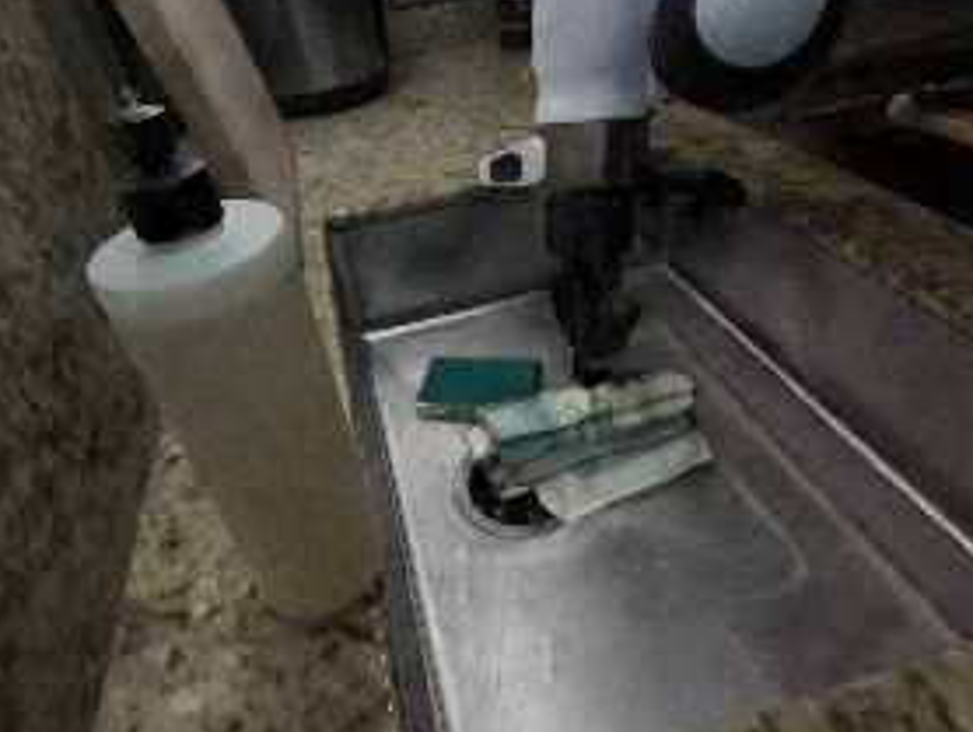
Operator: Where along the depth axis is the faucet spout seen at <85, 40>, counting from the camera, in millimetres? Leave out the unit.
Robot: 266
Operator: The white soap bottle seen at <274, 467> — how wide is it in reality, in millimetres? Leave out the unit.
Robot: 57
